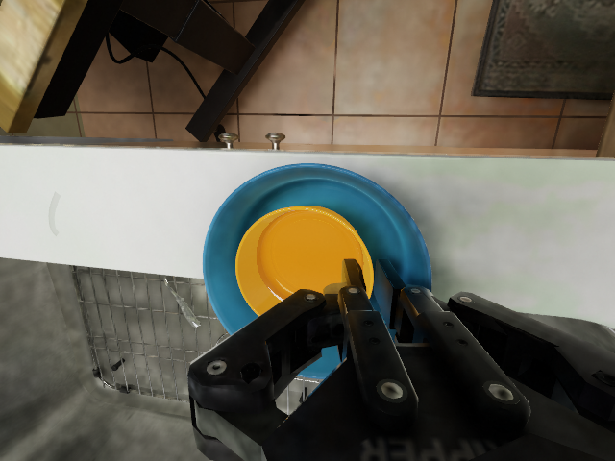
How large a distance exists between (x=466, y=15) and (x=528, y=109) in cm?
34.2

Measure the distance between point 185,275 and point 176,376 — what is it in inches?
18.91

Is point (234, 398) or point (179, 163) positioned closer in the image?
point (234, 398)

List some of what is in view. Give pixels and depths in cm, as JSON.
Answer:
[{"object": "fork", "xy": [192, 317], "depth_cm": 49.0}, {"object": "sink bottom grid", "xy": [98, 373], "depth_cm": 58.3}]

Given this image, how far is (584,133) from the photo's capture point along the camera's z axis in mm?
907

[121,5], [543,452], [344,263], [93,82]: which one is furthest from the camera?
[93,82]

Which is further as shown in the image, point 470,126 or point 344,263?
point 470,126

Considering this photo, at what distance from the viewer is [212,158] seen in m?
0.18

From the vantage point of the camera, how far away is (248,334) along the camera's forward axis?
0.09m

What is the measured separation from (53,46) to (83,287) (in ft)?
1.28

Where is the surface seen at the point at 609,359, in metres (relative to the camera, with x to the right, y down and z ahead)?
(0.087, 0.037, 0.085)

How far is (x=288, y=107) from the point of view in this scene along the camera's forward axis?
1045 millimetres

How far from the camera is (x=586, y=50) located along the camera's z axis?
0.84 m

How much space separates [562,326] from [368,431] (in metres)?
0.29

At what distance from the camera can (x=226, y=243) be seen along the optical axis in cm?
16.6

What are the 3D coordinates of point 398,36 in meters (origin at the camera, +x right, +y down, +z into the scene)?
(0.286, -0.609, 0.925)

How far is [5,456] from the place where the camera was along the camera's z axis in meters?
0.46

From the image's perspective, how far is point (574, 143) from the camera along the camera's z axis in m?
0.92
